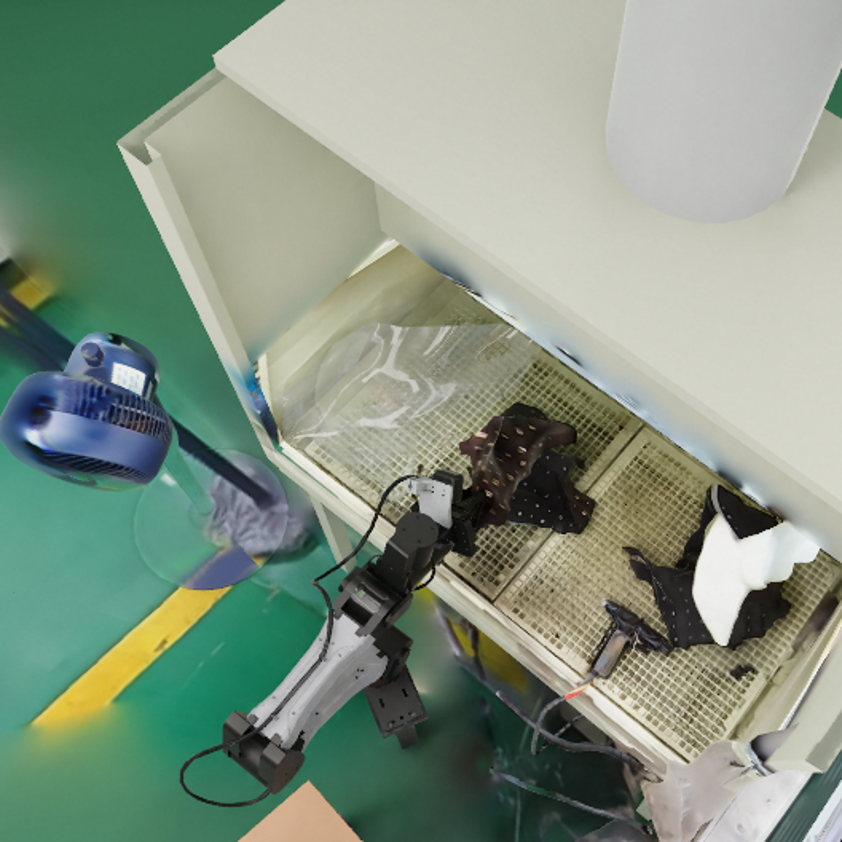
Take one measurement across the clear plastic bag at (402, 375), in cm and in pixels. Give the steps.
True size ≈ 23.6 cm
Edges: (376, 322), (434, 438)
Size in the image = √((434 - 376)² + (438 - 322)²) = 130 px
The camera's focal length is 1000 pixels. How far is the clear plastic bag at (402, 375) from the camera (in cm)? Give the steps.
Distance = focal length · true size / size in the image = 1000 · 23.6 / 130 = 181.5 cm
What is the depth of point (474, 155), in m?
1.102
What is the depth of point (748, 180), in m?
1.030
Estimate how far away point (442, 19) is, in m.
1.180
